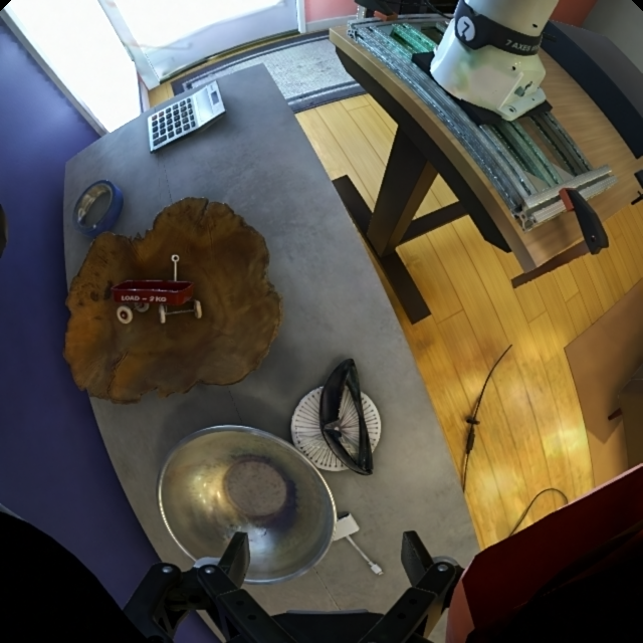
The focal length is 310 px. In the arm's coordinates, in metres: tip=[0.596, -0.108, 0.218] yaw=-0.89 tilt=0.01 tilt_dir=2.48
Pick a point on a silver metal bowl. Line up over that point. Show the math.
Silver metal bowl: at (257, 471)
Going straight down, the gripper lands at: (324, 452)
Offset right in the image ≈ -0.081 m
Offset up in the image ≈ -0.031 m
Image right, in the arm's axes = (cos(yaw), sin(yaw)) = (cos(-0.89), sin(-0.89)) = (0.629, -0.777)
Image up, in the arm's axes = (-sin(yaw), cos(yaw)) = (0.777, 0.629)
Move = offset right × image right + offset up × image up = -0.081 × (0.629, -0.777) + (-0.031) × (0.777, 0.629) = (-0.075, 0.043) m
Target = tip + move = (0.596, -0.108) + (-0.075, 0.043) = (0.521, -0.065) m
Distance to move = √((-0.075)² + 0.043²) = 0.086 m
Lined up before moving (within 0.02 m)? 0.086 ≥ 0.02, so no
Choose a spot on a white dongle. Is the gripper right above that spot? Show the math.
White dongle: at (346, 529)
Going straight down, the gripper lands at: (324, 452)
Offset right in the image ≈ 0.028 m
Offset up in the image ≈ -0.107 m
Image right, in the arm's axes = (cos(yaw), sin(yaw)) = (cos(-0.89), sin(-0.89)) = (0.629, -0.777)
Image up, in the arm's axes = (-sin(yaw), cos(yaw)) = (0.777, 0.629)
Move = offset right × image right + offset up × image up = 0.028 × (0.629, -0.777) + (-0.107) × (0.777, 0.629) = (-0.066, -0.089) m
Target = tip + move = (0.596, -0.108) + (-0.066, -0.089) = (0.530, -0.197) m
Distance to move = √((-0.066)² + (-0.089)²) = 0.111 m
Lined up (within 0.02 m)? 0.111 ≥ 0.02, so no
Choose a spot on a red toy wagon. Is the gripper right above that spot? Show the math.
Red toy wagon: at (161, 293)
Going straight down, the gripper lands at: (324, 452)
Offset right in the image ≈ -0.179 m
Offset up in the image ≈ 0.176 m
Image right, in the arm's axes = (cos(yaw), sin(yaw)) = (cos(-0.89), sin(-0.89)) = (0.629, -0.777)
Image up, in the arm's axes = (-sin(yaw), cos(yaw)) = (0.777, 0.629)
Move = offset right × image right + offset up × image up = -0.179 × (0.629, -0.777) + 0.176 × (0.777, 0.629) = (0.024, 0.250) m
Target = tip + move = (0.596, -0.108) + (0.024, 0.250) = (0.620, 0.142) m
Distance to move = √(0.024² + 0.250²) = 0.251 m
Lined up (within 0.02 m)? 0.251 ≥ 0.02, so no
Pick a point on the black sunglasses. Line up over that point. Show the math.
Black sunglasses: at (331, 397)
Going straight down, the gripper lands at: (324, 452)
Offset right in the image ≈ 0.007 m
Offset up in the image ≈ 0.069 m
Image right, in the arm's axes = (cos(yaw), sin(yaw)) = (cos(-0.89), sin(-0.89)) = (0.629, -0.777)
Image up, in the arm's axes = (-sin(yaw), cos(yaw)) = (0.777, 0.629)
Move = offset right × image right + offset up × image up = 0.007 × (0.629, -0.777) + 0.069 × (0.777, 0.629) = (0.058, 0.038) m
Target = tip + move = (0.596, -0.108) + (0.058, 0.038) = (0.654, -0.070) m
Distance to move = √(0.058² + 0.038²) = 0.069 m
Lined up before moving (within 0.02 m)? 0.069 ≥ 0.02, so no
